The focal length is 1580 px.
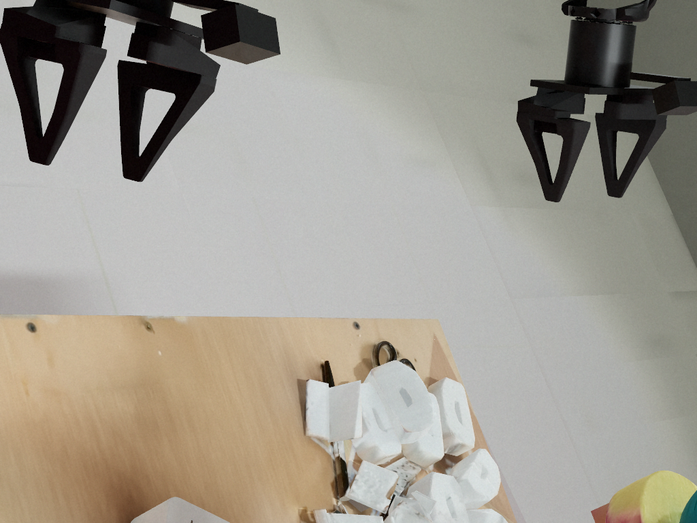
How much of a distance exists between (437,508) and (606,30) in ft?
1.424

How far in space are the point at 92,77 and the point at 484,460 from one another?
68.9 centimetres

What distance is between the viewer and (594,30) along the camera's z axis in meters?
1.348

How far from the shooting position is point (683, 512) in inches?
36.86

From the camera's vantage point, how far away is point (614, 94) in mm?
1349

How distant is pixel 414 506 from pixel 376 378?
13.0cm

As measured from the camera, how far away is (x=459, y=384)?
1526 mm

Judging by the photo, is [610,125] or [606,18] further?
[610,125]

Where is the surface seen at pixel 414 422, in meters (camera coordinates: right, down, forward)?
(0.059, 0.145, 1.422)

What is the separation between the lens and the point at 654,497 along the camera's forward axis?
37.12 inches

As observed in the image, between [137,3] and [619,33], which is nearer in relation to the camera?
[137,3]

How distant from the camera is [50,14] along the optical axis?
3.061ft

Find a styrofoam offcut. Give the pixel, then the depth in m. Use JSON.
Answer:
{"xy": [323, 411], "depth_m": 1.376}

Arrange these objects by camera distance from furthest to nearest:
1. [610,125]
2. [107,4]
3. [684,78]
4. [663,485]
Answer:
1. [610,125]
2. [684,78]
3. [663,485]
4. [107,4]

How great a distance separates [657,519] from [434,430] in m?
0.539

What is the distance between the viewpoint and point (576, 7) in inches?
53.39

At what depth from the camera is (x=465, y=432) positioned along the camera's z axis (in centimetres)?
149.6

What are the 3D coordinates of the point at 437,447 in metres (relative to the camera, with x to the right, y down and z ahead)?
(0.082, 0.171, 1.453)
